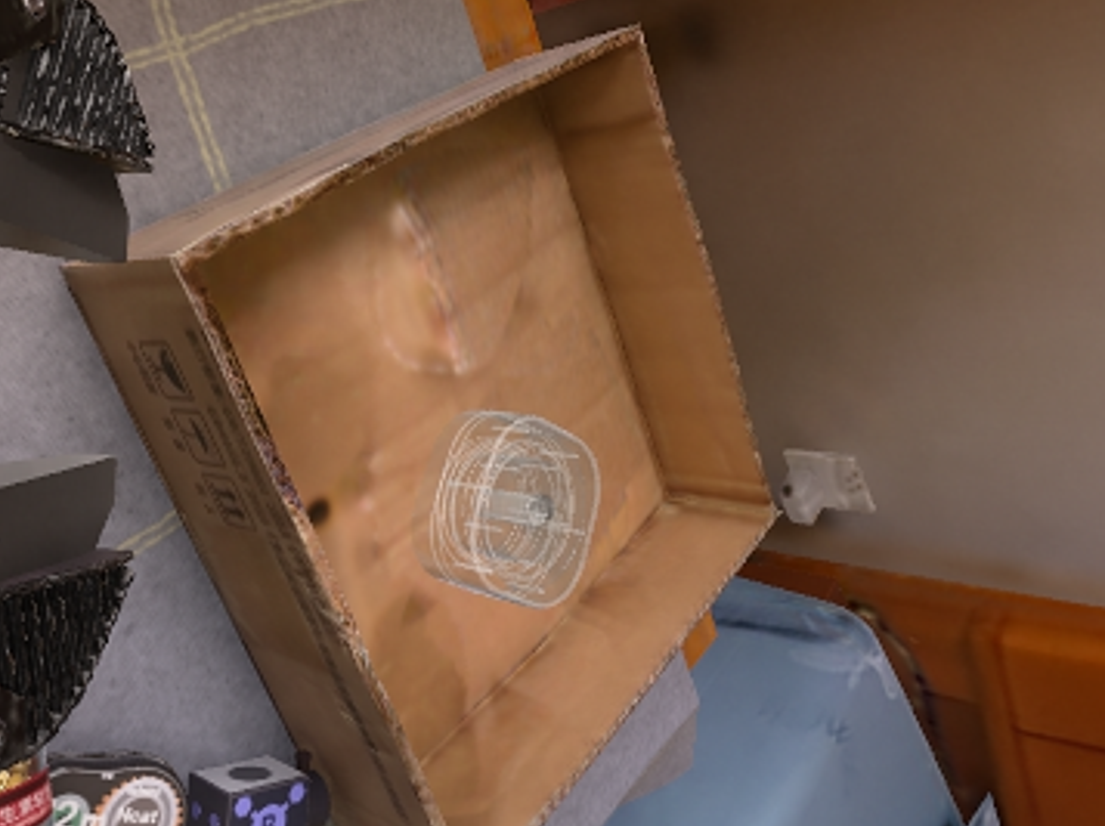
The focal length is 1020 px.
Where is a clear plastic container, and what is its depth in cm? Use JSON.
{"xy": [515, 536], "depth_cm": 40.0}
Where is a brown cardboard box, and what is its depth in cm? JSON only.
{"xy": [363, 332], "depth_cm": 39.6}
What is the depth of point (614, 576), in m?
0.488
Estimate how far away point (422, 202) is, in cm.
41.9
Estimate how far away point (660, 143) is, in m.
0.445
